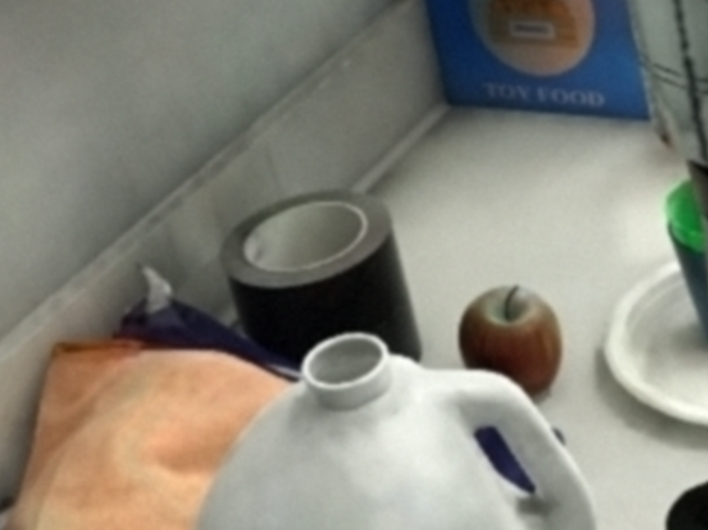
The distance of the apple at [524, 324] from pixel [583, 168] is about 0.282 meters.
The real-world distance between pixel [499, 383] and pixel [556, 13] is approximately 0.642 meters.
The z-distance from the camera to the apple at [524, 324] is 0.893 meters.
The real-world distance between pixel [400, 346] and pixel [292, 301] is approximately 0.086 meters.
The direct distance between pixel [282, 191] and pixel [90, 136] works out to 0.193 meters.
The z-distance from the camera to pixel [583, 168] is 1.142 meters.
